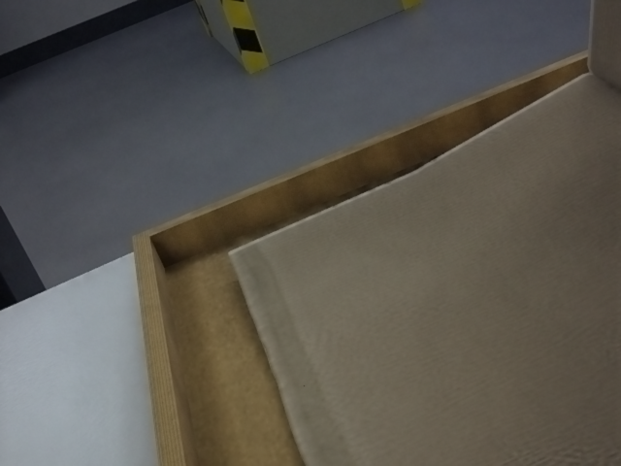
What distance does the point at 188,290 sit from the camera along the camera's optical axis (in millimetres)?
408

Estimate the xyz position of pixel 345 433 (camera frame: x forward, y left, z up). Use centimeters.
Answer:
(28.3, -1.0, -5.9)

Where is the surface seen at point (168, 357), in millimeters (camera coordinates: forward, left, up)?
(331, 49, -43)

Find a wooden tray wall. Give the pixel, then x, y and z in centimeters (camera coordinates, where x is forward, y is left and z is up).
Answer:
(510,96), at (43.9, -9.1, 6.2)

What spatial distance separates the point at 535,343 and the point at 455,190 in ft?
0.34

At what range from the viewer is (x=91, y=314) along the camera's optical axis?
1.437ft

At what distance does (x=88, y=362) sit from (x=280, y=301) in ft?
0.31

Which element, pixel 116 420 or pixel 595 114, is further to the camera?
pixel 595 114

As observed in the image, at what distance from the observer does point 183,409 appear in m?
0.32

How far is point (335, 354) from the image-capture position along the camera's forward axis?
0.32 metres

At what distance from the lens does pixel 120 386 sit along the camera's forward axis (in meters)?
0.37

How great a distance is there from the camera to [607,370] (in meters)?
0.27

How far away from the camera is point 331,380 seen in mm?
309

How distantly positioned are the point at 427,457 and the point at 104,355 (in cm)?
18.1

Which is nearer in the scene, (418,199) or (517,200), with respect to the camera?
(517,200)

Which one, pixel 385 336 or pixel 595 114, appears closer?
pixel 385 336

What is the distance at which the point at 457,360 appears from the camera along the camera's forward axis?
0.967 ft
